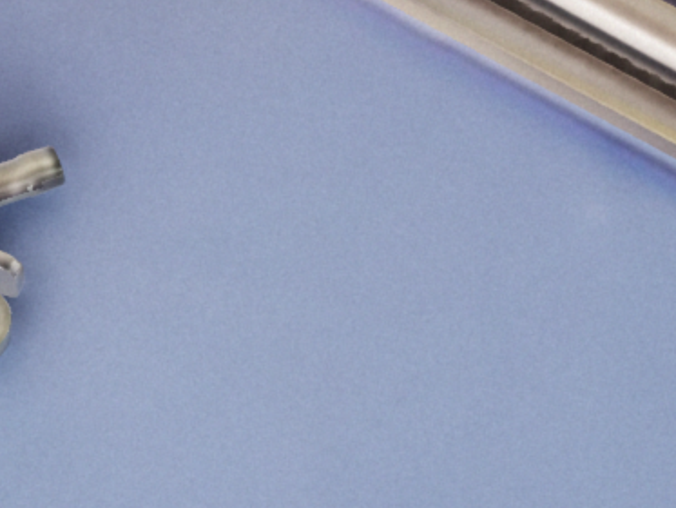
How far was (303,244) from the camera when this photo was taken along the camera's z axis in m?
0.51

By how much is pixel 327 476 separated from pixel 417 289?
0.097ft

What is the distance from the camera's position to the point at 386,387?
1.648ft

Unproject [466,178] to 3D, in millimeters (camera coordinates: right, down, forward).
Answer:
(17, -10, 516)

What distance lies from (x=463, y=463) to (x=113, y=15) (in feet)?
0.26

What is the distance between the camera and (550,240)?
20.19 inches

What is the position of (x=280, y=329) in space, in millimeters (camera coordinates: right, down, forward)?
(-8, 10, 505)

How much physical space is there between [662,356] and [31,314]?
8.3 centimetres

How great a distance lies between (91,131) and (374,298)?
1.77 inches

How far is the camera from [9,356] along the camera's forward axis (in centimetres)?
50.2

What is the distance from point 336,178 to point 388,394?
0.03 metres

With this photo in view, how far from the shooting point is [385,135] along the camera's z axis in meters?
0.52

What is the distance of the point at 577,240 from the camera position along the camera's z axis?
0.51 metres

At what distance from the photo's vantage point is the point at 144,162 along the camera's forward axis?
515 mm

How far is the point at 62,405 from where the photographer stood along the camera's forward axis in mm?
499

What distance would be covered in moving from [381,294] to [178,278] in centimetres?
2.7

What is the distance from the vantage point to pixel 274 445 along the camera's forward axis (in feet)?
1.63

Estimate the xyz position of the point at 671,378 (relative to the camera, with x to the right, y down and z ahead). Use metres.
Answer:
(0.044, 0.016, 0.505)
